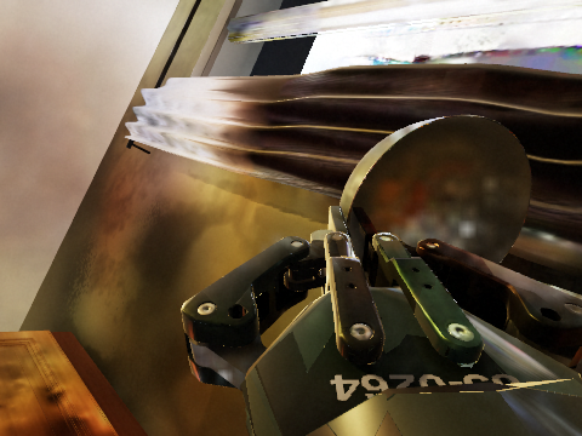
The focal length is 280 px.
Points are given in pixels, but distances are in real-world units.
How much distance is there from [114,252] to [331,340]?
1.159 metres

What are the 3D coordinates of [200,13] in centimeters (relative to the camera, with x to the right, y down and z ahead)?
(-38.3, -87.5, 122.7)

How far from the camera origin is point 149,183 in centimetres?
105.0

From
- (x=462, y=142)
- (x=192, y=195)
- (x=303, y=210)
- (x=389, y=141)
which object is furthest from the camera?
(x=192, y=195)

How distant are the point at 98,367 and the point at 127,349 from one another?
5.64 inches

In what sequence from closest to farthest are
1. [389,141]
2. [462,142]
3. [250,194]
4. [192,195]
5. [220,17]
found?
[389,141] < [462,142] < [250,194] < [192,195] < [220,17]

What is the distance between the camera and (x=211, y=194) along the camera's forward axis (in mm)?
861

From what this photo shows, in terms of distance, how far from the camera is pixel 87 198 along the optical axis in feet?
4.160

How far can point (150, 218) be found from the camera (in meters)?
0.984

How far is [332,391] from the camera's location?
63 mm

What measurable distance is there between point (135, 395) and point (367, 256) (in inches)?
36.27

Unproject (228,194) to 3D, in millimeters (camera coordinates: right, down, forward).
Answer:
(-177, -68, 823)

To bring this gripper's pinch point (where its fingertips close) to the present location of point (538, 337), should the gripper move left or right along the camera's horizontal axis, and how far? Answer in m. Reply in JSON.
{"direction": "right", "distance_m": 0.040}

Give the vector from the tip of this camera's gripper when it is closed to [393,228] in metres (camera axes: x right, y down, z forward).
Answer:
(0.049, 0.006, 0.052)

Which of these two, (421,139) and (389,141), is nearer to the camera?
(389,141)

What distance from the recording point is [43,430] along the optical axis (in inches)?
23.68

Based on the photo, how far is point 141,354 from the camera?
0.820 meters

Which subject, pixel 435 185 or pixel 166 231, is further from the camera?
pixel 166 231

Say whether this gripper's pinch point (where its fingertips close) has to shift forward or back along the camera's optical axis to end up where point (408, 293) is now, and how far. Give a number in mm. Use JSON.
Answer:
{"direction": "back", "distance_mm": 82}

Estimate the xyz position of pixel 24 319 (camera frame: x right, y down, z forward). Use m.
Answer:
(-1.123, 0.429, 1.242)

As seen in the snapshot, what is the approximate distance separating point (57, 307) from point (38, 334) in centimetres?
27.4

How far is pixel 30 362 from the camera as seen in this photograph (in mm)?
784

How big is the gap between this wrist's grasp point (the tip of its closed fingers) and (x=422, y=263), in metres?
0.074

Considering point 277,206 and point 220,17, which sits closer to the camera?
point 277,206

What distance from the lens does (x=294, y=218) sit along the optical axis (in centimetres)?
68.3

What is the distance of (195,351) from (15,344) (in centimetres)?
109.6

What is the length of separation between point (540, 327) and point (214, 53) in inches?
47.75
